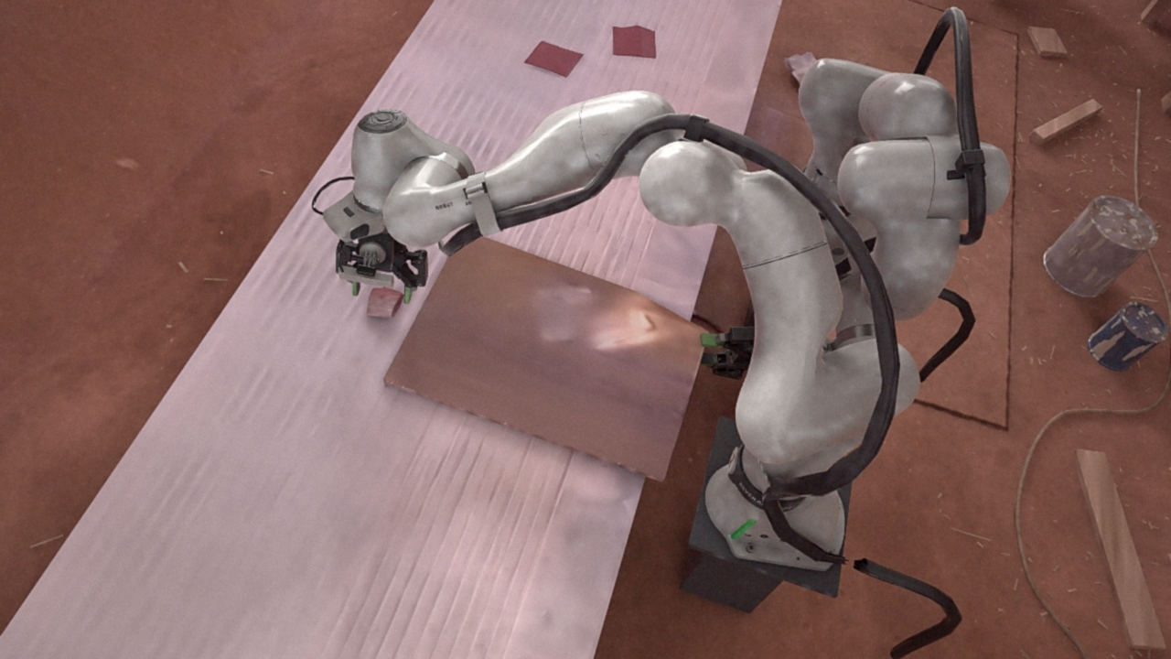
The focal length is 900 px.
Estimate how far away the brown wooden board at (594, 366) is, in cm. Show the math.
Physical size ≈ 48.4 cm
Edges: (422, 305), (688, 400)
Size in the image = √((688 − 422)² + (400 − 305)²) = 282 px
Depth = focal length × physical size / size in the image = 900 × 48.4 / 282 = 154.5 cm
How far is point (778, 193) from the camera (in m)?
1.087
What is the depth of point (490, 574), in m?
1.312
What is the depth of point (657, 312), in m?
1.615
